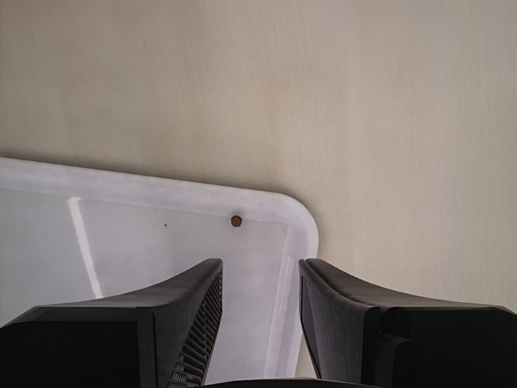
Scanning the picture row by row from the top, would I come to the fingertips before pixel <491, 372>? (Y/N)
Y

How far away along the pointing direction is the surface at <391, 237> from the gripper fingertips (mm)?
69 millimeters

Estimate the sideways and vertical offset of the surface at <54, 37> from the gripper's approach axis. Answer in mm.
left: 124 millimeters, up: 126 millimeters

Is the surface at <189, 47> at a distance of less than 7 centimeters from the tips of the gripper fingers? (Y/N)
N

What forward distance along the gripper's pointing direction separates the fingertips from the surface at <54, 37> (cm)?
6.1 centimeters

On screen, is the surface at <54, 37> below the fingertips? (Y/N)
N

